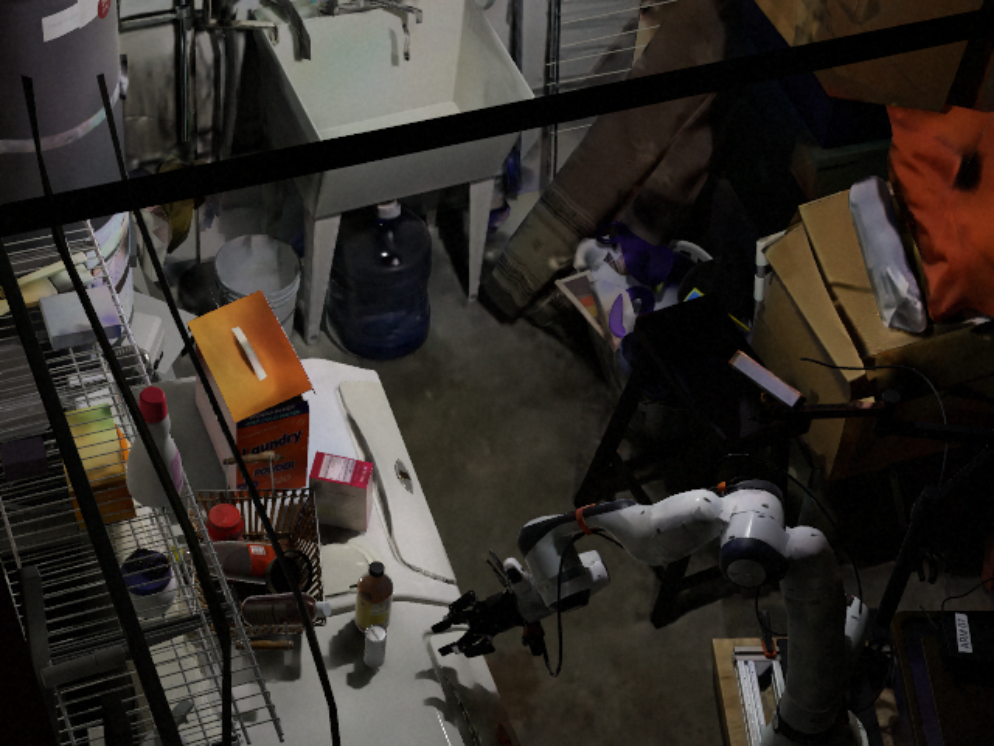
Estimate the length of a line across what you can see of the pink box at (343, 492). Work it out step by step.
Actual size ≈ 13.5 cm
Edge pixels: (309, 485), (372, 498)
Size in pixels = √((372 - 309)² + (498 - 485)²) = 64 px
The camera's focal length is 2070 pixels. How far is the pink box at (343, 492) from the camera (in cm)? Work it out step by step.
Distance from the camera = focal length × actual size / size in pixels = 2070 × 13.5 / 64 = 436.6 cm
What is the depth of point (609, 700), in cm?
513.7
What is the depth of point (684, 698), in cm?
516.0
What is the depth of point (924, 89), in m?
4.936
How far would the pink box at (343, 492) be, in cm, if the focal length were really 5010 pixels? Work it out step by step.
Distance from the camera = focal length × actual size / size in pixels = 5010 × 13.5 / 64 = 1056.8 cm
